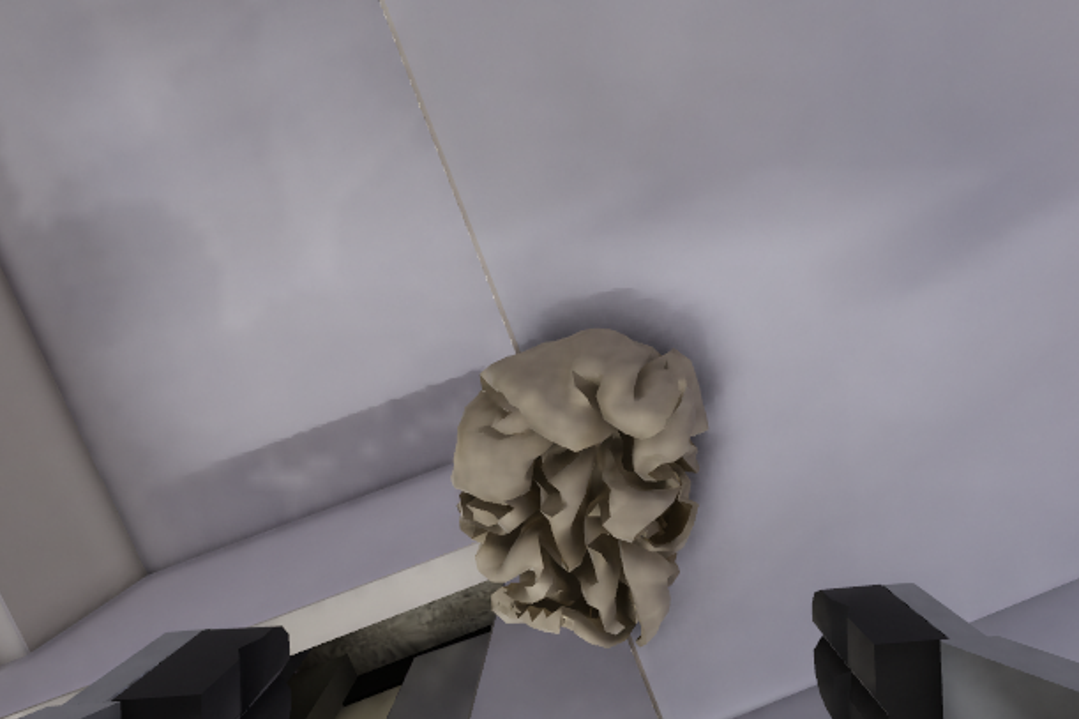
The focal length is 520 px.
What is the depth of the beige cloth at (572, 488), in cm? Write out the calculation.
True span ≈ 8.3 cm
Opposite edges: (537, 628), (612, 330)
Span in pixels = √((612 − 537)² + (628 − 330)²) = 307 px
Depth = focal length × true span / span in pixels = 520 × 8.3 / 307 = 14.1 cm
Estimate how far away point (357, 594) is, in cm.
19.4
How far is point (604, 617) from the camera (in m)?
0.14
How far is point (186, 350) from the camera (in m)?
0.31
